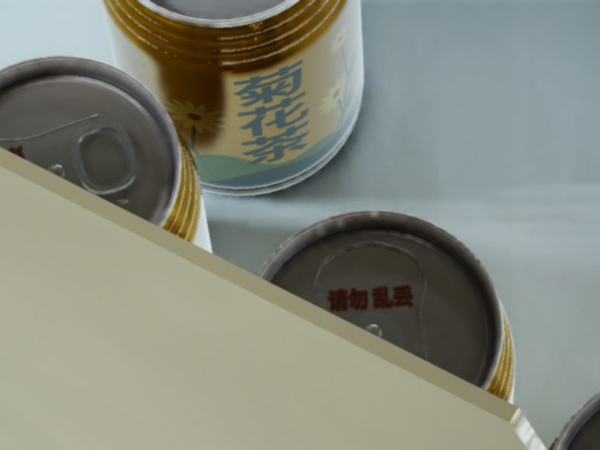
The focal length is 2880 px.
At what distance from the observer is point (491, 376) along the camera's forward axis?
0.63 m

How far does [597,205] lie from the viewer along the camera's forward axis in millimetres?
748

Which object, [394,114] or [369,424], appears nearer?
[369,424]

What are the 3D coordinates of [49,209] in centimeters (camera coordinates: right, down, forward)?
(-4.2, -0.3, 48.8)

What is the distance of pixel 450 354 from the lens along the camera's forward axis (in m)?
0.64

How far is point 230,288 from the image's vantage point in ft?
1.55

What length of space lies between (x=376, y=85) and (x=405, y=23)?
0.066ft

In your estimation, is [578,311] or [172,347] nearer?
[172,347]

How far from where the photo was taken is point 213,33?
2.217ft

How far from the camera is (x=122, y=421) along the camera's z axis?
0.57m

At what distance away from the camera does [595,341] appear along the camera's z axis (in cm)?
73.2

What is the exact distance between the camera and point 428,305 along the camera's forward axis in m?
0.64

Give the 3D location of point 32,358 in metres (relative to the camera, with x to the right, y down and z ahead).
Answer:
(-0.053, 0.027, 0.572)

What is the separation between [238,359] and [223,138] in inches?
8.79

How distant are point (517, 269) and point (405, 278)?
100mm

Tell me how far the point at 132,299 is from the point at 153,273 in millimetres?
20

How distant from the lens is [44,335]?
554 mm

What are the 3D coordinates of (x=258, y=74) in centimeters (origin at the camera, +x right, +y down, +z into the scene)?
(-1.0, -3.6, 69.0)

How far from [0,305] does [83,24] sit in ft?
0.77

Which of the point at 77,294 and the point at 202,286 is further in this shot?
the point at 77,294

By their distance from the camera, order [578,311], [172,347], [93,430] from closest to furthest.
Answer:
[172,347] < [93,430] < [578,311]

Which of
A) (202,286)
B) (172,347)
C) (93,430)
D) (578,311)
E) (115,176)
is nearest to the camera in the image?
(202,286)

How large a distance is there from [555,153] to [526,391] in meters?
0.07
